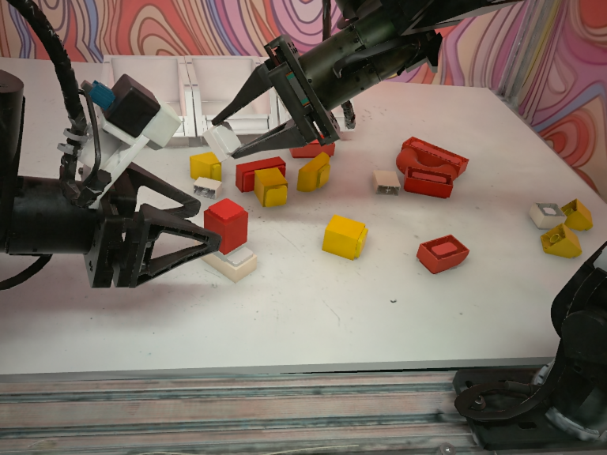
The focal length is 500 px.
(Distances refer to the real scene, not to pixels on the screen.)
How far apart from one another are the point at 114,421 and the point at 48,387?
2.61 inches

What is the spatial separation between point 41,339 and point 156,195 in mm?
238

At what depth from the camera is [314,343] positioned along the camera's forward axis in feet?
1.534

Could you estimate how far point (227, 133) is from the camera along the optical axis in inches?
18.80

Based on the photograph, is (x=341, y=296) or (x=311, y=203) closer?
(x=341, y=296)

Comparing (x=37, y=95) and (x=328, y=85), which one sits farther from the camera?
(x=37, y=95)

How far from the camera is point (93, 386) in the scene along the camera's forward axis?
0.413 metres

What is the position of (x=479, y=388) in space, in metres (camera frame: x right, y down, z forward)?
(0.148, 0.135, 0.420)

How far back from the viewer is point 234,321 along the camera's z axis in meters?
0.479

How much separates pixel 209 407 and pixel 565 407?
11.41 inches

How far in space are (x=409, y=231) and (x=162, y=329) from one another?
12.60 inches

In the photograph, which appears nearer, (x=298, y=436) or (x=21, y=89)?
(x=21, y=89)

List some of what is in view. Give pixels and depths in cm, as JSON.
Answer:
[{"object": "long white toy brick", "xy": [248, 259], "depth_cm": 52.2}, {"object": "yellow toy brick", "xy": [337, 240], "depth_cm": 56.0}, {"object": "red toy brick", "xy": [444, 246], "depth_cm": 56.9}]

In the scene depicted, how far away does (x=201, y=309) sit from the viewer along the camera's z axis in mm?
486

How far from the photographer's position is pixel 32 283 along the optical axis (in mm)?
490

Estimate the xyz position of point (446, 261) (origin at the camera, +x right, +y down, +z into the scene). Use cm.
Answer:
(15.8, 3.8, 55.4)

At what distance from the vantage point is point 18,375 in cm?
41.2

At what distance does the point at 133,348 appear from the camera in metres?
0.442
